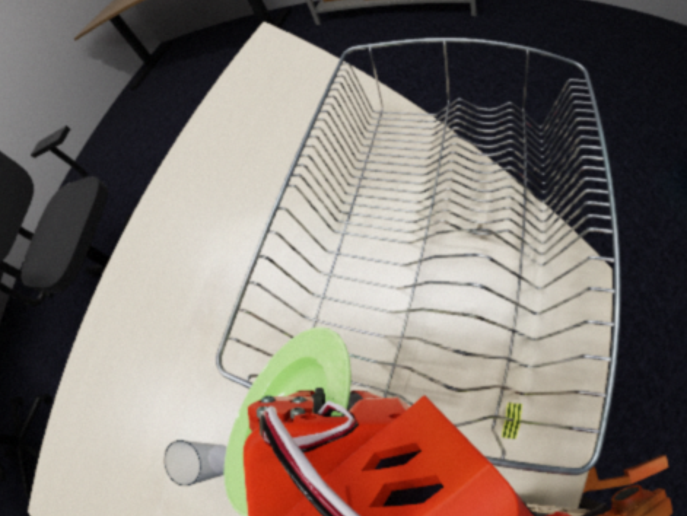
is the metal dish rack located at (241, 293) behind the spot at pixel (145, 325) depth-wise
Reply YES or NO.
NO
Looking at this photo, is the transparent cup located at (193, 458) farther from the camera than the spot at pixel (150, 200)? Reply YES or NO.
NO
For my depth test, please say which of the spot at pixel (330, 357) and the spot at pixel (518, 229) is the farther object.
the spot at pixel (518, 229)
